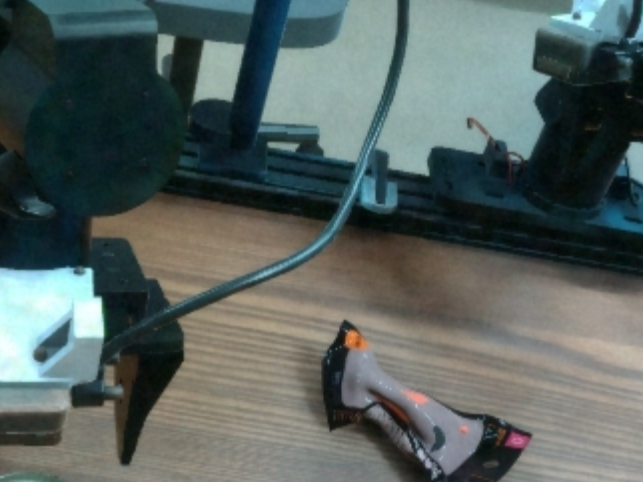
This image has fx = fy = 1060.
distant one of the spot at pixel x=66, y=287, the spot at pixel x=38, y=83:
the spot at pixel x=66, y=287
range to the spot at pixel x=610, y=359:
76.9 cm
sensor-to-spot at pixel x=26, y=417 distance:
37.9 cm
the spot at pixel x=274, y=353 z distance from camera:
69.3 cm
farther object (the spot at pixel x=476, y=297 | the spot at pixel x=4, y=247):
the spot at pixel x=476, y=297
